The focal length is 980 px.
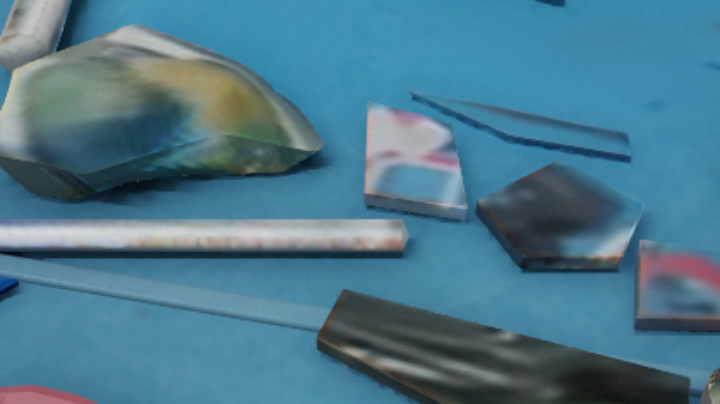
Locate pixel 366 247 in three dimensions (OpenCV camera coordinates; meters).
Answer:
(0.001, 0.007, 0.156)

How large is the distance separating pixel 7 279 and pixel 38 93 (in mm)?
37

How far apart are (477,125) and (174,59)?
5.8cm

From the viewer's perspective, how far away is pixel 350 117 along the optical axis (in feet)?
0.603

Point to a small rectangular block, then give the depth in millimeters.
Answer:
[707, 293], 147 millimeters

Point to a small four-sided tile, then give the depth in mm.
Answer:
(408, 163), 168 mm

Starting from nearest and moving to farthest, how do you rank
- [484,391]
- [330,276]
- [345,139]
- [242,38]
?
1. [484,391]
2. [330,276]
3. [345,139]
4. [242,38]

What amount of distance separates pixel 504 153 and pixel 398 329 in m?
0.047

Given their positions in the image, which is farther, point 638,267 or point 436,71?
point 436,71

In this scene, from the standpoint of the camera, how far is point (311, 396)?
141mm

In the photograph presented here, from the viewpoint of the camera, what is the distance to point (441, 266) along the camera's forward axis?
0.517 ft

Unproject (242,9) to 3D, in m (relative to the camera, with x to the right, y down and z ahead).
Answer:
(-0.025, -0.041, 0.210)

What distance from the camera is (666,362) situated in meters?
0.144

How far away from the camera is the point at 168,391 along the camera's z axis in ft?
0.466

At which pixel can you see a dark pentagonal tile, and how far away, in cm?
(599,218), 15.8 cm

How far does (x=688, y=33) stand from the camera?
19.9cm

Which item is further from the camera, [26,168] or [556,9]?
[556,9]

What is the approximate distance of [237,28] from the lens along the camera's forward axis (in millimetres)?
205

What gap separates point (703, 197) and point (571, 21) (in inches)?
2.11

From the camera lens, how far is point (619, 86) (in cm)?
18.8
